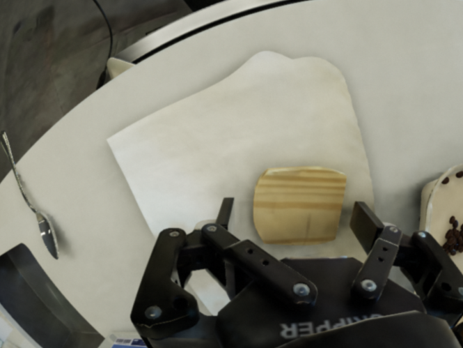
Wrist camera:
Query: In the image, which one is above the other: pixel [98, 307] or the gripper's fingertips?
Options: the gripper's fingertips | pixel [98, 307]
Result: the gripper's fingertips
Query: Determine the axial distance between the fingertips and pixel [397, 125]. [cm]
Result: 0.7 cm
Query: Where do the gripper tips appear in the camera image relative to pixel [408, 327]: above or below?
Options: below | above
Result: above
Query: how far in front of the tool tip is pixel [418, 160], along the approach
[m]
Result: 0.007 m
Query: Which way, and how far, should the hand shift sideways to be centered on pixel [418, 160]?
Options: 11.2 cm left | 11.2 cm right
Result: 11.2 cm right
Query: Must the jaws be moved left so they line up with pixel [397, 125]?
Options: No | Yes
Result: No
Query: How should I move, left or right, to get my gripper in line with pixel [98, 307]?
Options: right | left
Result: left
